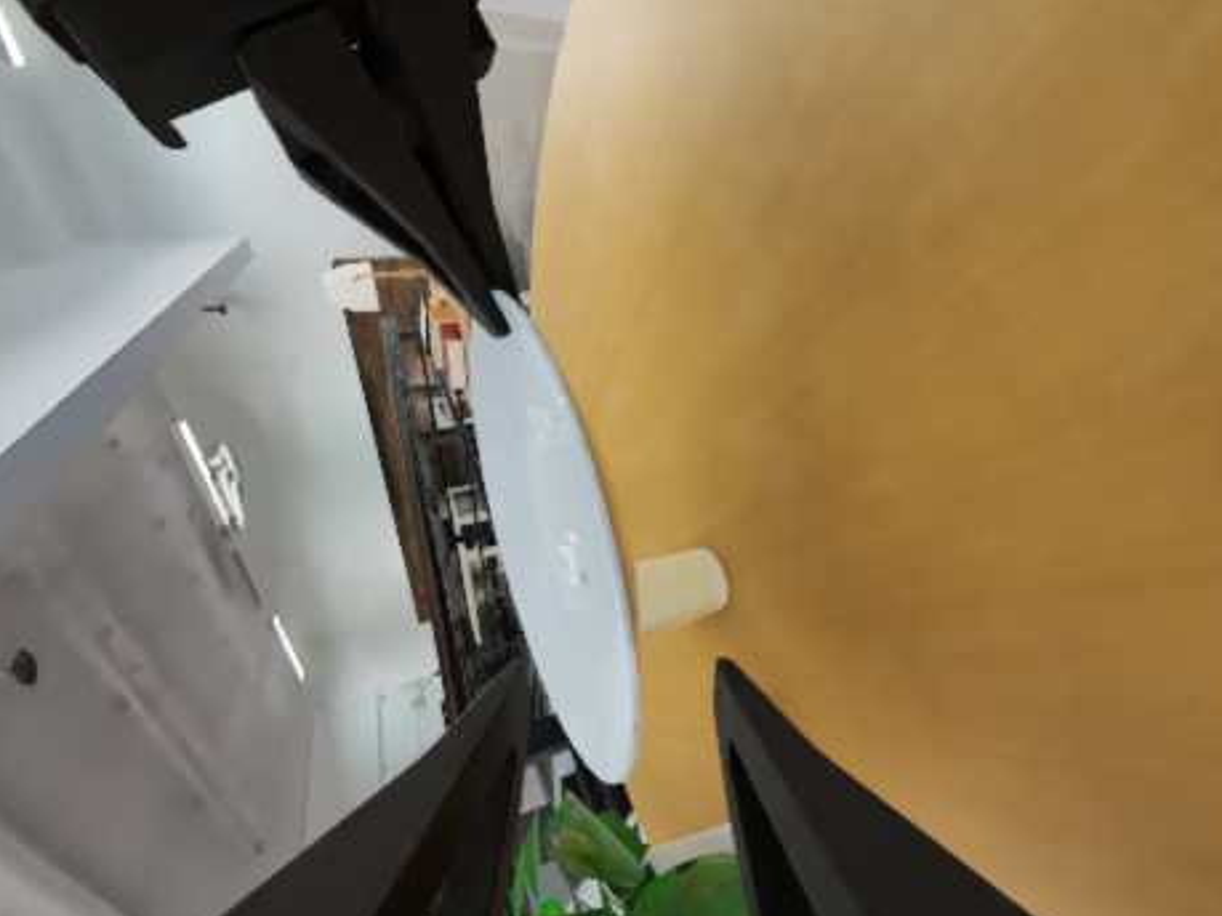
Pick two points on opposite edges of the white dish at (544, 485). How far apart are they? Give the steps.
Actual size ≈ 13.1 cm
Opposite edges: (501, 290), (624, 779)
Apparent size = √((624 − 501)² + (779 − 290)²) = 504 px
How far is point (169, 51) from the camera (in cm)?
9.3
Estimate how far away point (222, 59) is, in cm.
10.1
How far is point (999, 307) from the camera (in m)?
0.174
